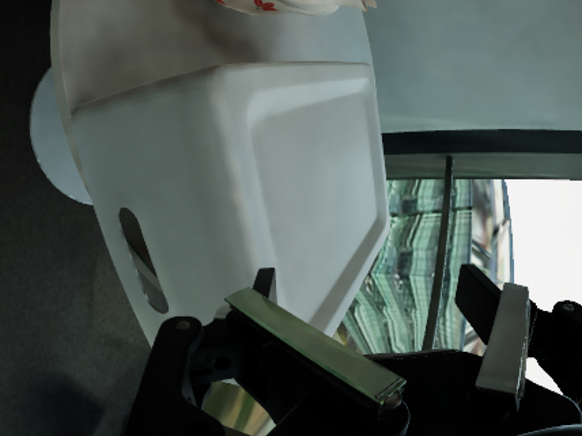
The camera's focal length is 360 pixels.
Prompt: Tell me the distance from the viewpoint to point (169, 6). Use m. Roughly is fine.
Response: 0.34 m

Prompt: Can you tell how much farther the camera is from point (97, 304) than from point (317, 345)? Use m. Roughly is fine.
Response: 0.92 m

Prompt: What's the camera's distance to point (49, 405)? Use m. Roughly is fine.
Response: 0.80 m

Prompt: Estimate depth: point (307, 174). Use m. Roughly is fine.
Response: 0.32 m

Prompt: What's the distance to the white box located at (275, 169) from the camera position? Use m. Roughly is fine.
Response: 0.27 m

Prompt: Which has the larger depth value, point (74, 188) or point (505, 137)?
Response: point (505, 137)

Prompt: Say how far the white box located at (275, 169) is from point (169, 6). Use m. Roughly is fine.
Response: 0.25 m

